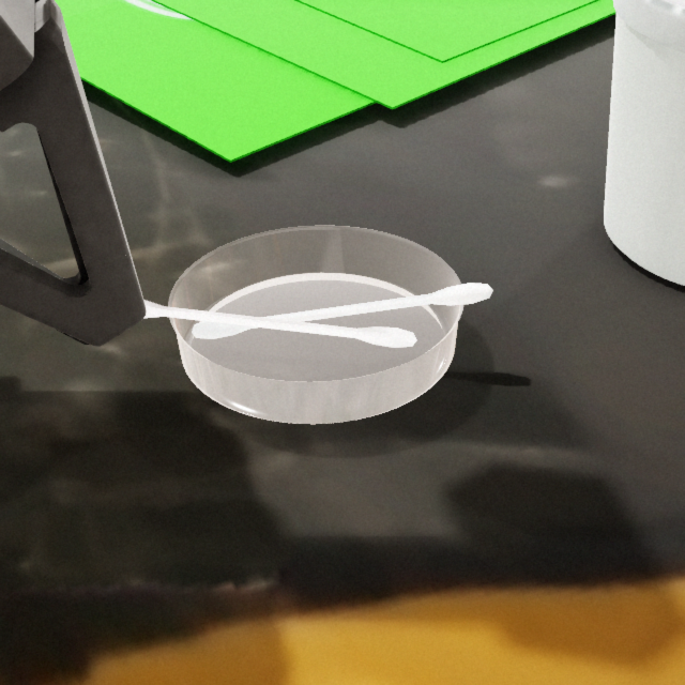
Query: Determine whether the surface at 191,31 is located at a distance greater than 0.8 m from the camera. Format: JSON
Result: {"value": false}
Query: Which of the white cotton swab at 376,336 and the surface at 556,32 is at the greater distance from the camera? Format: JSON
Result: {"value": "surface at 556,32"}
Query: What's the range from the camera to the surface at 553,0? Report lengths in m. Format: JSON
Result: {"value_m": 0.520}
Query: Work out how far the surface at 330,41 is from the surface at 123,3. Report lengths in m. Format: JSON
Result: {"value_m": 0.088}
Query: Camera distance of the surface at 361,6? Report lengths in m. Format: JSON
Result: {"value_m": 0.516}
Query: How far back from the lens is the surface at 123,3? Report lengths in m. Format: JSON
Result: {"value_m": 0.525}
